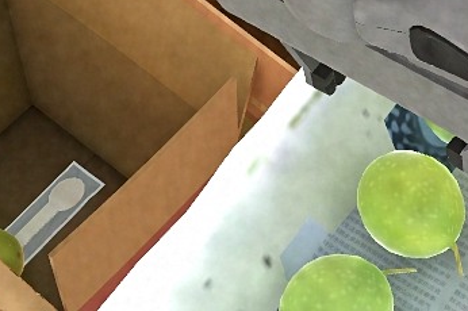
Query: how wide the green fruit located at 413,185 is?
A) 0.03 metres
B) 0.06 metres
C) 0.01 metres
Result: B)
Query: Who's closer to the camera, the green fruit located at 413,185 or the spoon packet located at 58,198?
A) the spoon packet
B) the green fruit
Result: B)
